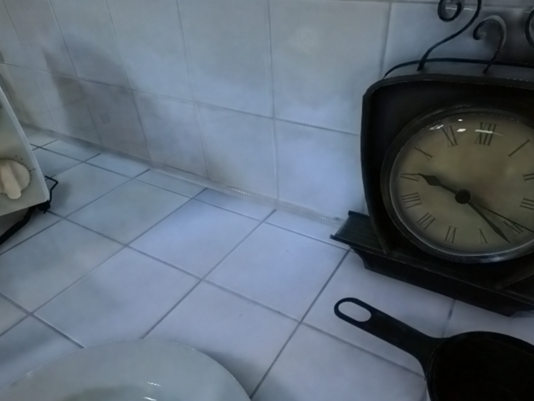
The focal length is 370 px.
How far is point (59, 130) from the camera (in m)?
0.637
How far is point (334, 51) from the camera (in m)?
0.325
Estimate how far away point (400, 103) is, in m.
0.278
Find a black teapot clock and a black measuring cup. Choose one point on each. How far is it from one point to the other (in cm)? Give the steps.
Black teapot clock: at (520, 145), depth ≈ 24.3 cm
Black measuring cup: at (422, 347), depth ≈ 25.0 cm
Offset in the image plane ≈ 14.9 cm
Depth offset = 25.0 - 24.3 = 0.7 cm
Total distance = √(offset in the image plane² + depth offset²) = √(14.9² + 0.7²) = 14.9 cm
